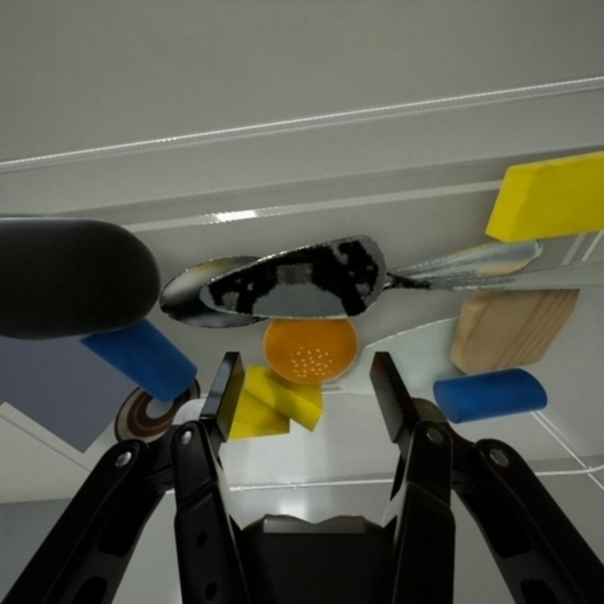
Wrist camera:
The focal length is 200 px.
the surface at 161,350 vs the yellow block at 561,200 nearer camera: yellow block at 561,200
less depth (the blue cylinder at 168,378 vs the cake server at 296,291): cake server
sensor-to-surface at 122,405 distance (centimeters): 13.5
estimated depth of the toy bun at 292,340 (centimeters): 11.7
